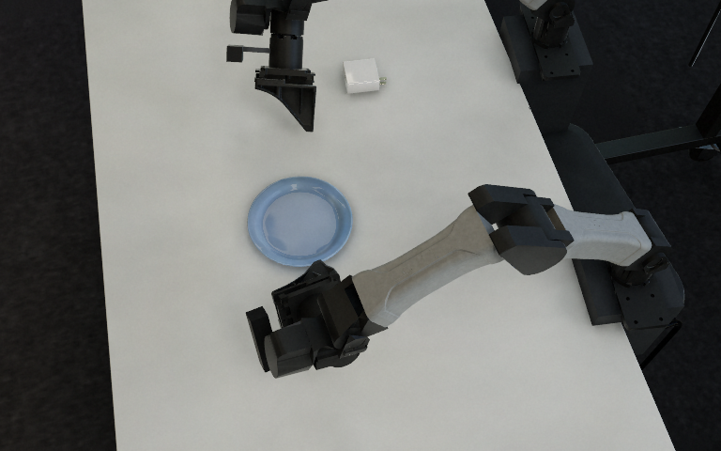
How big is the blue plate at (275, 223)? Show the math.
Physical span ≈ 17.6 cm
Edge pixels: (247, 221), (352, 221)
Span in the image = 352 − 247 = 105 px
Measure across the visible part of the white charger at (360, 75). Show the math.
Physical span ≈ 6.3 cm
Edge pixels: (344, 77), (378, 74)
Span in the image = √((378 − 344)² + (77 − 74)²) = 34 px
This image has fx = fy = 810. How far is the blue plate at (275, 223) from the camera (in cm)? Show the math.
Distance from the camera = focal length × physical span ÷ span in the image = 810 × 17.6 ÷ 105 = 135.8 cm
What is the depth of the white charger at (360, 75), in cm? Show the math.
Distance from the camera = focal length × physical span ÷ span in the image = 810 × 6.3 ÷ 34 = 150.1 cm
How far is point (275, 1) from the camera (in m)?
1.31
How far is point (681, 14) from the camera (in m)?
2.67
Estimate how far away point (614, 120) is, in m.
2.44
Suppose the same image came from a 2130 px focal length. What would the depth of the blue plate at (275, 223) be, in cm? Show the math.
Distance from the camera = focal length × physical span ÷ span in the image = 2130 × 17.6 ÷ 105 = 357.0 cm
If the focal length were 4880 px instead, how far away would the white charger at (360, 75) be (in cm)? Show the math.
Distance from the camera = focal length × physical span ÷ span in the image = 4880 × 6.3 ÷ 34 = 904.2 cm
